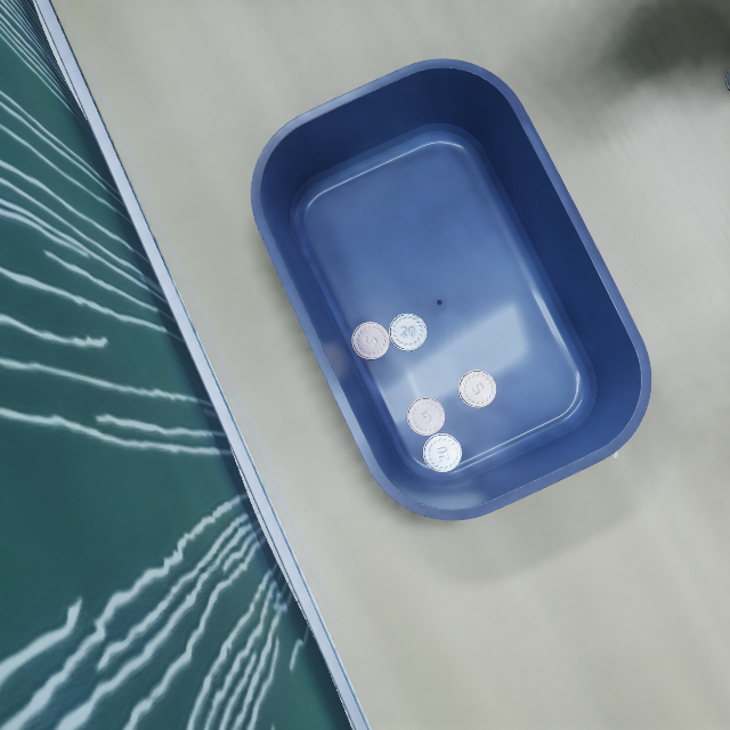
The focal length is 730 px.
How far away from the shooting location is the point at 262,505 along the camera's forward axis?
1.669 ft

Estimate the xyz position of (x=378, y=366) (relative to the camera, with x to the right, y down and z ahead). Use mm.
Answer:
(8, 1, 461)

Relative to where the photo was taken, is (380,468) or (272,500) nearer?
(380,468)

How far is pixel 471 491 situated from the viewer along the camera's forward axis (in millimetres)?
419

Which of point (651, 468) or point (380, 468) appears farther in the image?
point (651, 468)

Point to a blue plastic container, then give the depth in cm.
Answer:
[351, 211], 47.2 cm

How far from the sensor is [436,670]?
0.446 metres

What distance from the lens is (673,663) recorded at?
44.2 cm

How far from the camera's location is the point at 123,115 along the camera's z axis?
19.25 inches

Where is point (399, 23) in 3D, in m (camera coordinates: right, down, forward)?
(0.023, -0.228, 0.489)

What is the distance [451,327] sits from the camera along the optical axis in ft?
1.513

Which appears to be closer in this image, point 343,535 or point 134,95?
point 343,535

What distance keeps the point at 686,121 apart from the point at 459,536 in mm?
305

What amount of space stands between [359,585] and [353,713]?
106mm

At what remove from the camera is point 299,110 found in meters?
0.485

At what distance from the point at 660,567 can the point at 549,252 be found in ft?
0.669

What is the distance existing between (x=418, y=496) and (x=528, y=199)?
0.188 m

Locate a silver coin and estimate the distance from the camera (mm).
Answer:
(445,447), 453 mm

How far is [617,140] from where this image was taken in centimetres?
47.5
